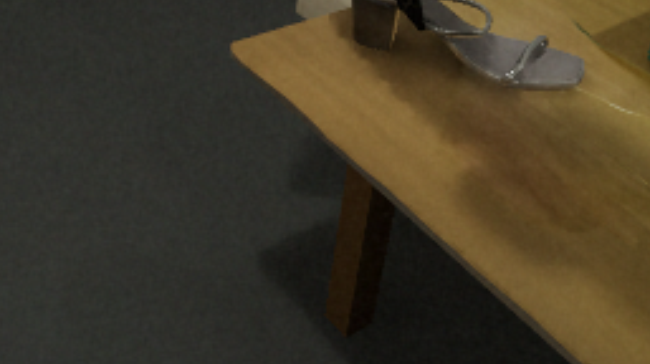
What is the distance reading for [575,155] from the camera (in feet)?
2.61

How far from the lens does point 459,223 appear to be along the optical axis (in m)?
0.71

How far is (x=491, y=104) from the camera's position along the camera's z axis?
845mm

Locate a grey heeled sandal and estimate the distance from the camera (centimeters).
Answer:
(532,61), 89.2 centimeters

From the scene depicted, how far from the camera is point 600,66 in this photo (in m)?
0.92

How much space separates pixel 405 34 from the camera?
0.93 metres

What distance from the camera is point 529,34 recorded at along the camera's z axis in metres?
0.96

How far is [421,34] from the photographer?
93.5 cm

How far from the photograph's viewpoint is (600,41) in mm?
963
